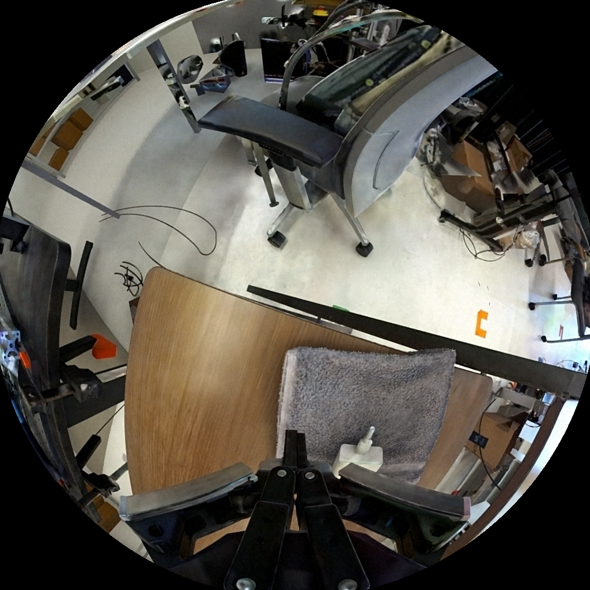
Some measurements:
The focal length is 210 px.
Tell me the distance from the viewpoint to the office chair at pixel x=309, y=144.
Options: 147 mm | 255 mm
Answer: 255 mm
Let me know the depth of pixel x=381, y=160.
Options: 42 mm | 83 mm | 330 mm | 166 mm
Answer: 330 mm
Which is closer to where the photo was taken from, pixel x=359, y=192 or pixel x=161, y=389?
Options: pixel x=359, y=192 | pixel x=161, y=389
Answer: pixel x=161, y=389
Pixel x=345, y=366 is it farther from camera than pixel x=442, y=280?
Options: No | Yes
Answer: No
